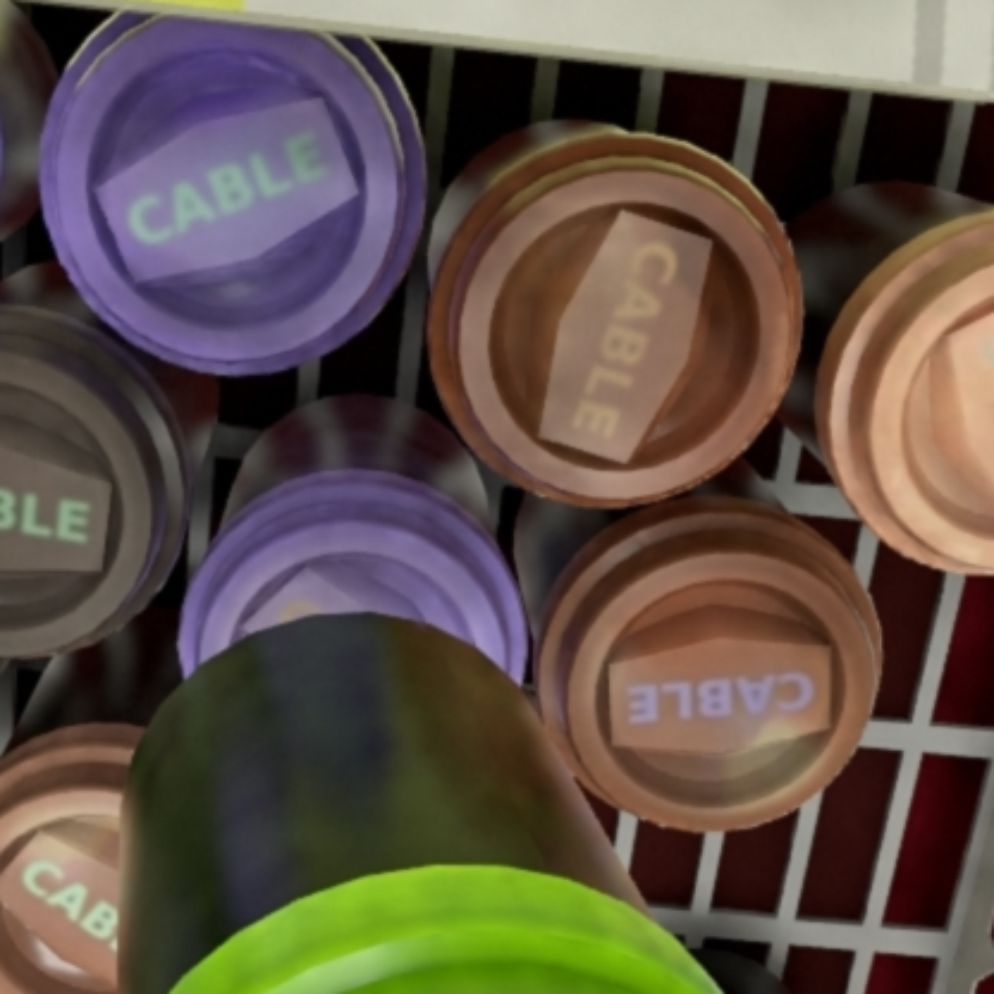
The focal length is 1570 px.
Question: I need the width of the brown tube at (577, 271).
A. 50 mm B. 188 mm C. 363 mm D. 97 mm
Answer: A.

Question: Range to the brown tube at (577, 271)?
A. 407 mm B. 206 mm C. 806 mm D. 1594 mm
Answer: B.

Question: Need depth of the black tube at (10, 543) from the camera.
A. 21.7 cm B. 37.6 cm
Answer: A.

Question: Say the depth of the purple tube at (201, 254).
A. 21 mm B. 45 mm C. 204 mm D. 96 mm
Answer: C.

